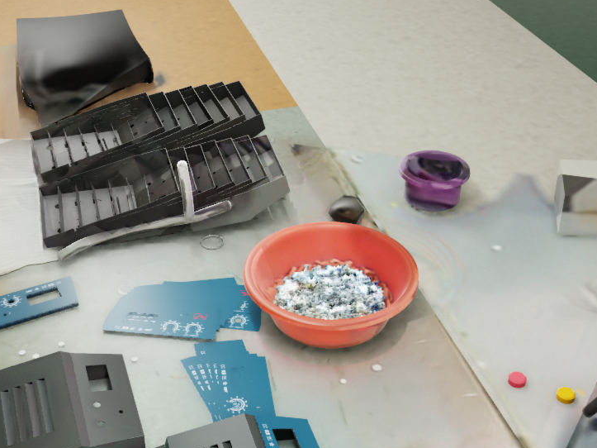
> Pixel (341, 55) is how far from the camera? In metres, please. Just the number.
2.02
> how much further is the purple tub located at (437, 174) than the dark grey casing located at (14, 407) from the cam
In metres, please. Just the number.
0.47
> Which object lies further away from the lens, pixel (102, 154) or pixel (135, 3)?
pixel (135, 3)
> Work out how far the black casing located at (229, 150) is from the camera's viewpoint. In metres, please. Just the number.
1.55
> Distance of pixel (35, 202) from the lens? In metres, please. Just the number.
1.50
